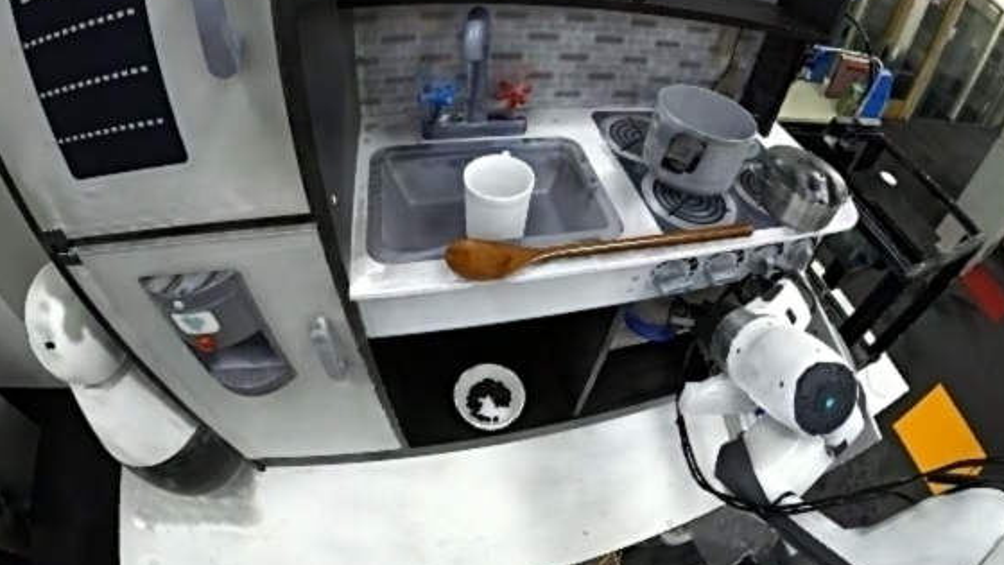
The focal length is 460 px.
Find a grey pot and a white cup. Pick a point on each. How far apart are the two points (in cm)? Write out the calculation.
Grey pot: at (676, 153), depth ≈ 43.9 cm
White cup: at (501, 207), depth ≈ 43.5 cm
Difference across the image ≈ 17.8 cm
Depth difference = 43.9 - 43.5 = 0.4 cm
Straight-line distance = sqrt(difference across the image^2 + depth difference^2) = sqrt(17.8^2 + 0.4^2) = 17.8 cm
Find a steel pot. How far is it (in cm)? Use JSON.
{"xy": [782, 208], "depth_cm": 50.0}
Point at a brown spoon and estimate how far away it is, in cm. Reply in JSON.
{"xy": [486, 255], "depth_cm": 40.3}
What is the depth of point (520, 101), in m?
0.51
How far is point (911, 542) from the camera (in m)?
0.21
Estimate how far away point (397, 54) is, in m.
0.50
